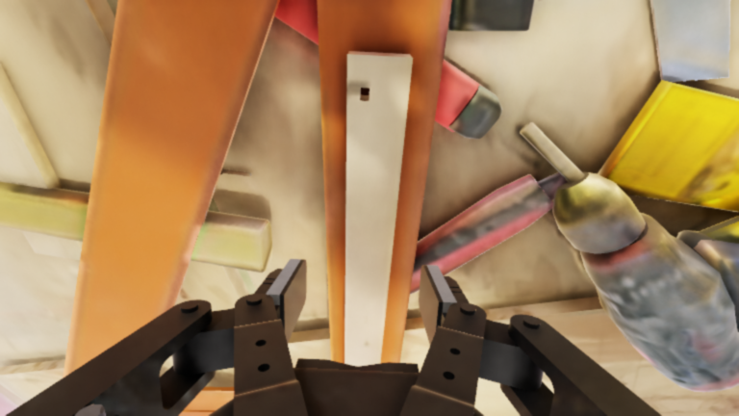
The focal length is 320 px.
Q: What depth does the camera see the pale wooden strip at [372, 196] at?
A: It's 190 mm away.
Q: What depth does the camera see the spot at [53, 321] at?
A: It's 339 mm away.
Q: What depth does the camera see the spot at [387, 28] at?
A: It's 155 mm away.
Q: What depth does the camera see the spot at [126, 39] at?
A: It's 158 mm away.
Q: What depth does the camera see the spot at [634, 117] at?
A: It's 185 mm away.
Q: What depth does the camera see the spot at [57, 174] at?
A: It's 236 mm away.
